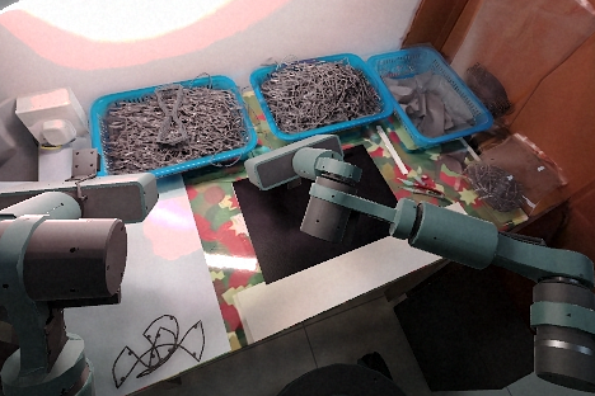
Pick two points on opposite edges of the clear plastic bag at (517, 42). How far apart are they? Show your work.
Actual size ~ 22.4 cm
Endpoints: (479, 7), (551, 73)
Size in pixels = sqrt((551 - 479)**2 + (73 - 7)**2) = 98 px
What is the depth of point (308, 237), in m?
0.65
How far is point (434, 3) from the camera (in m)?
0.83
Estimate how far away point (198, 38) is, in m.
0.69
